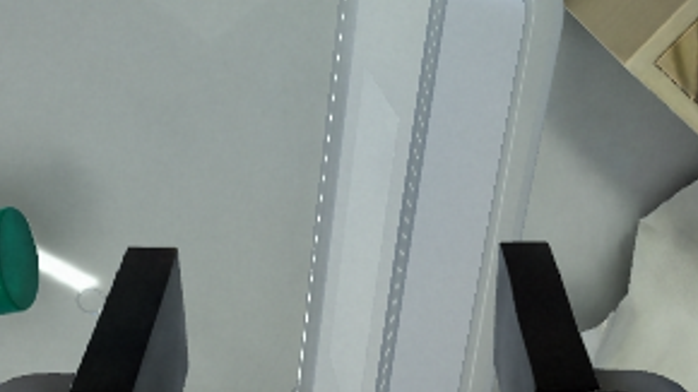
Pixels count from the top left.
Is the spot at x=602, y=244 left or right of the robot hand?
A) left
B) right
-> B
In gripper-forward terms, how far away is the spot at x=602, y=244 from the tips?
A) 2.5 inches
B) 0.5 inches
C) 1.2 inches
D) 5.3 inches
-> D
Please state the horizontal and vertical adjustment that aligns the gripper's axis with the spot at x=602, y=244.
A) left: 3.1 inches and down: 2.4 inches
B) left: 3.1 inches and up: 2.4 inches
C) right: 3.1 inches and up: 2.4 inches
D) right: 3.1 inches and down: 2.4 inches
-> D
